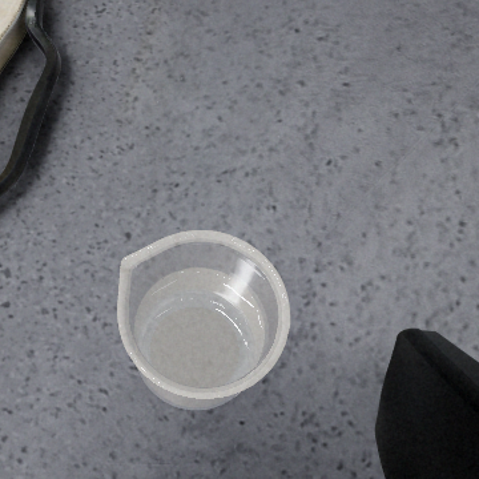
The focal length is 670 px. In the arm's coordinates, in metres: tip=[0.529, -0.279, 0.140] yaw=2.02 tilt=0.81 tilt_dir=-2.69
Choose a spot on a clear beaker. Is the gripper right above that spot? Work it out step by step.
Clear beaker: at (213, 322)
Where the gripper would land: (146, 435)
Error right in the picture ≈ 0.021 m
Error up in the picture ≈ 0.033 m
Picture right, in the arm's axes = (cos(yaw), sin(yaw)) = (cos(2.02), sin(2.02)) = (-0.434, 0.901)
Picture up, in the arm's axes = (-sin(yaw), cos(yaw)) = (-0.901, -0.434)
Move = error right * picture right + error up * picture up = 0.021 * (-0.434, 0.901) + 0.033 * (-0.901, -0.434) = (-0.039, 0.005) m
New position = tip + move = (0.529, -0.279) + (-0.039, 0.005) = (0.490, -0.274) m
Length of the move = sqrt((-0.039)^2 + 0.005^2) = 0.039 m
Lined up (within 0.02 m)? 0.039 >= 0.02, so no
